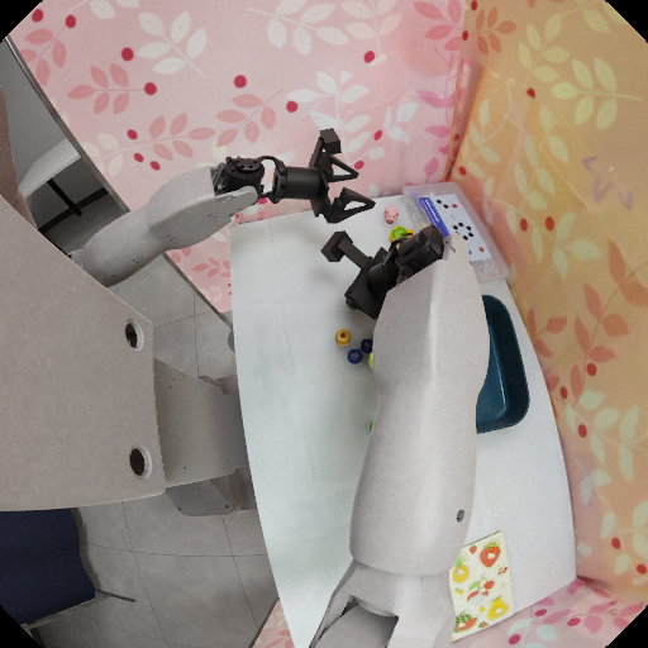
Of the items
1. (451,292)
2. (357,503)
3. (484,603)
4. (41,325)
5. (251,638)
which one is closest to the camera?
(41,325)

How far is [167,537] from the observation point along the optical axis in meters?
1.017

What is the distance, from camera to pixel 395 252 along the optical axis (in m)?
0.379

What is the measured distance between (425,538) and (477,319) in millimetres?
201

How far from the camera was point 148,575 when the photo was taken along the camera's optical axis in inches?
36.38

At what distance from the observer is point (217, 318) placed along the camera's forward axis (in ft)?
4.692

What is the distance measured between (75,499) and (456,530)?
265mm

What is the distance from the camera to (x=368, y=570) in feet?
0.566

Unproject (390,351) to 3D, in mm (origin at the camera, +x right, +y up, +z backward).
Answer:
(61, -25, -268)

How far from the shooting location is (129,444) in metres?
0.193

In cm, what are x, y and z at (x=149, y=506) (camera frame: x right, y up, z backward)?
(-85.3, -89.6, -107.8)

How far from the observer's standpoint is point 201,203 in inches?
14.94

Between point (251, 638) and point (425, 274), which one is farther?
point (251, 638)

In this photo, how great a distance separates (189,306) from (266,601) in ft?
5.005

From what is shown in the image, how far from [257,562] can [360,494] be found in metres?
1.217

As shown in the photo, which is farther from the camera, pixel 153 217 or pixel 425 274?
pixel 153 217

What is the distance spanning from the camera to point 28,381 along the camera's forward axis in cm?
11.0

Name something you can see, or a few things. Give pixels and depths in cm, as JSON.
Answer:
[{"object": "fruit puzzle board", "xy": [499, 575], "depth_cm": 33.8}]
